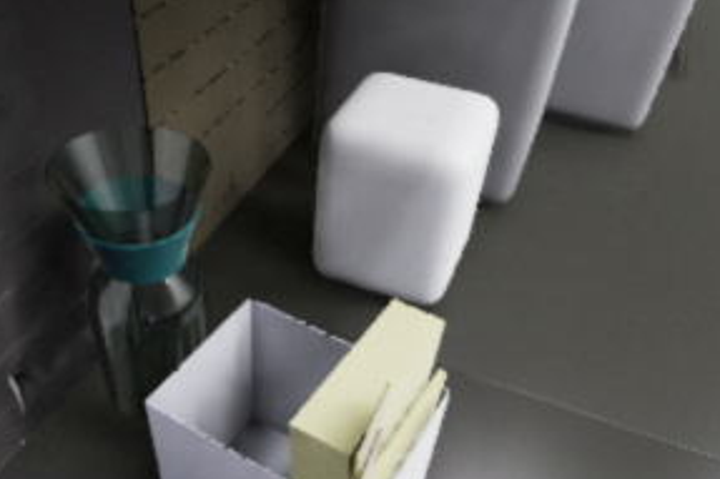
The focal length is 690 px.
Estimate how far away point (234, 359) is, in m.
0.539
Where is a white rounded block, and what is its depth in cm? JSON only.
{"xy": [425, 204], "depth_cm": 64.0}
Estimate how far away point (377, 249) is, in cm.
69.7
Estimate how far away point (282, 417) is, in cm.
59.5
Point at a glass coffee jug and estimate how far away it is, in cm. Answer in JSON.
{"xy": [159, 322], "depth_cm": 53.7}
